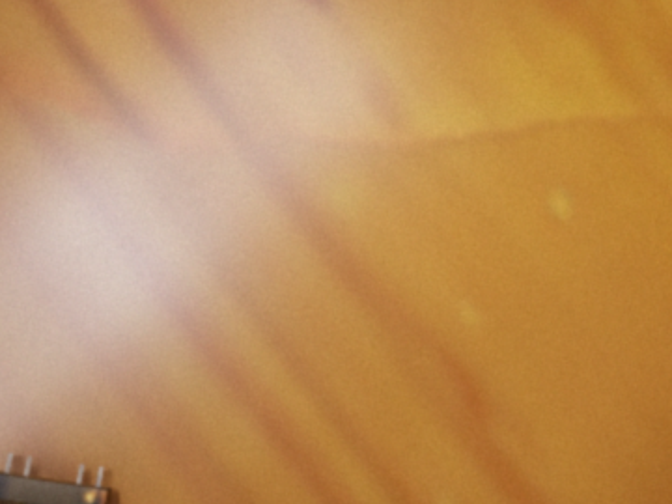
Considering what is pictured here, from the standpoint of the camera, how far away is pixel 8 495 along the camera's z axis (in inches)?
5.49

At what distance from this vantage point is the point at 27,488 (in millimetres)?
140

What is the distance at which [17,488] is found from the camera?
0.140m

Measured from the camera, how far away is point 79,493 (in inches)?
5.51

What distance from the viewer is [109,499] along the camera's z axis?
14.2cm

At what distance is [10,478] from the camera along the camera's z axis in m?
0.140

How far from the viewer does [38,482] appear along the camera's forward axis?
0.140 meters

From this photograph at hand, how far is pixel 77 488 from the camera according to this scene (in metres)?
0.140
